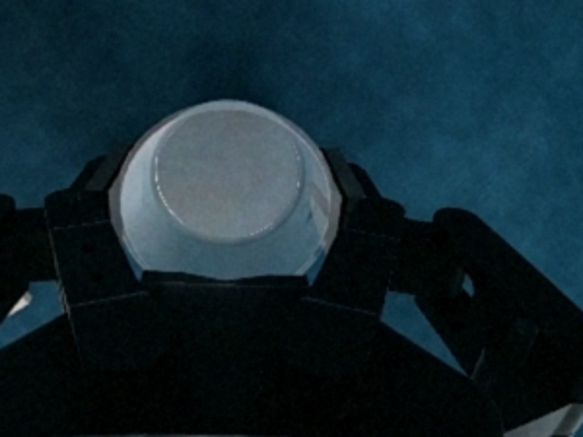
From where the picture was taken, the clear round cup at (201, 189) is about 17.4 cm away.
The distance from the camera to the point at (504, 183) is 20.6 cm.
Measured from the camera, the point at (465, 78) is 18.5 cm away.
